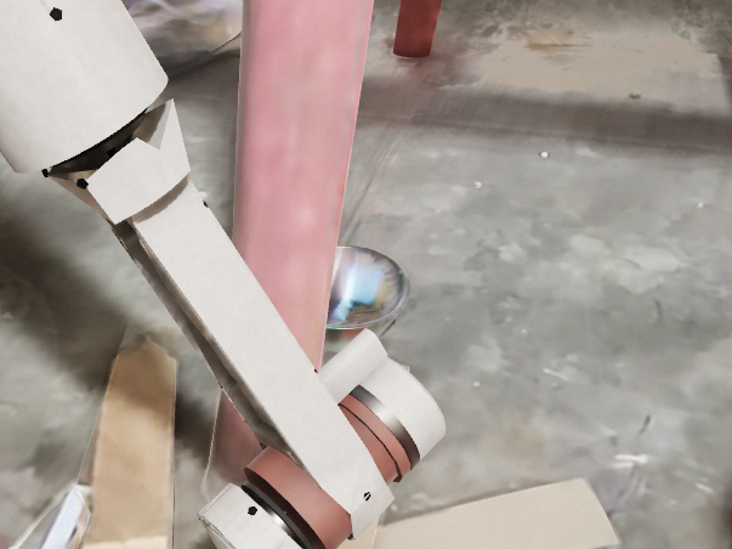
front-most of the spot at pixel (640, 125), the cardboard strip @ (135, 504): cardboard strip @ (135, 504)
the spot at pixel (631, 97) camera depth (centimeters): 96
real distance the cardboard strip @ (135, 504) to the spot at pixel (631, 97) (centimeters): 69
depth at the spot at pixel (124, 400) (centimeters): 57
